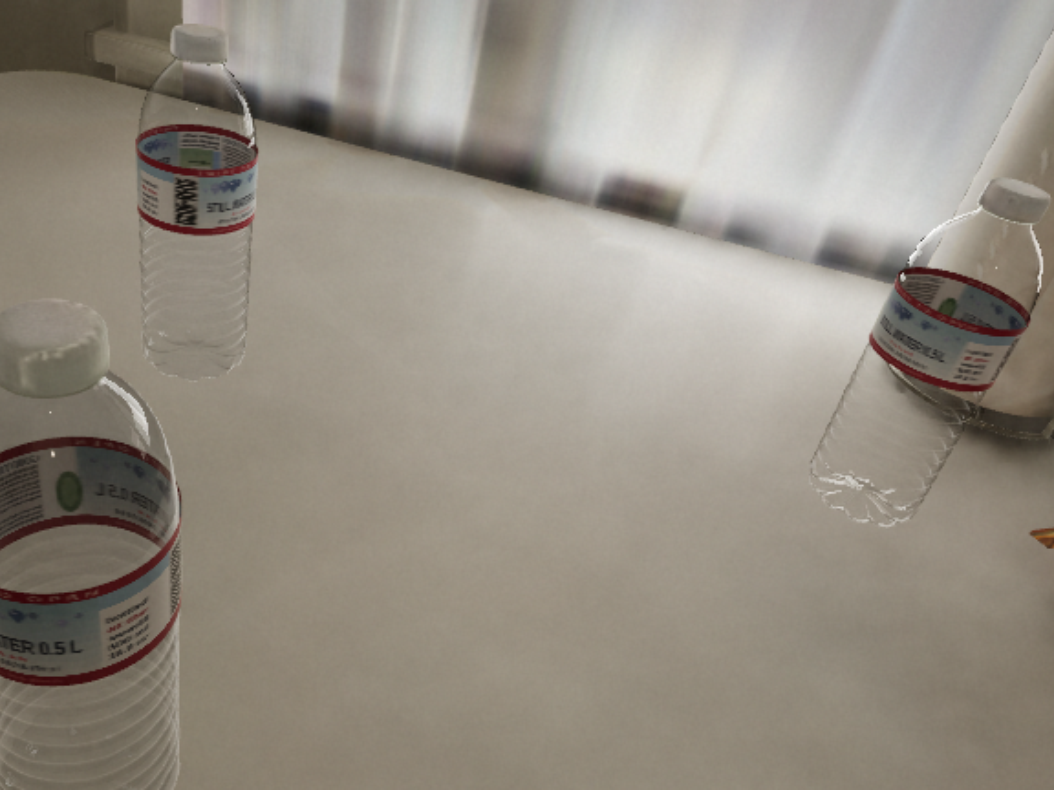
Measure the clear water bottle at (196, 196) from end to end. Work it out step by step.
Real size ≈ 17.7 cm
Edge pixels: (196, 62), (196, 379)
Apparent size = 379 - 62 = 317 px
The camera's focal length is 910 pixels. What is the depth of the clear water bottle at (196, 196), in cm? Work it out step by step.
Distance = focal length × real size / apparent size = 910 × 17.7 / 317 = 50.8 cm
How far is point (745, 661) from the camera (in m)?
0.43
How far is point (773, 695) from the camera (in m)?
0.41
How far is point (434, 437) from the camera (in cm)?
53.3
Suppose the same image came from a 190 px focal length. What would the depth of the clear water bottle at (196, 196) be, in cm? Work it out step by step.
Distance = focal length × real size / apparent size = 190 × 17.7 / 317 = 10.6 cm
